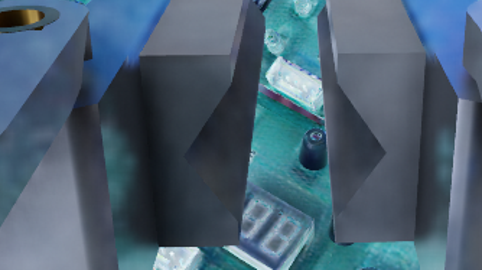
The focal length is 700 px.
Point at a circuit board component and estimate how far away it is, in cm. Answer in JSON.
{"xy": [315, 155], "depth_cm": 16.4}
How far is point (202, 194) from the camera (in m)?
0.063
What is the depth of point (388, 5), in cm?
7.2
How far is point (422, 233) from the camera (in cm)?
6.2
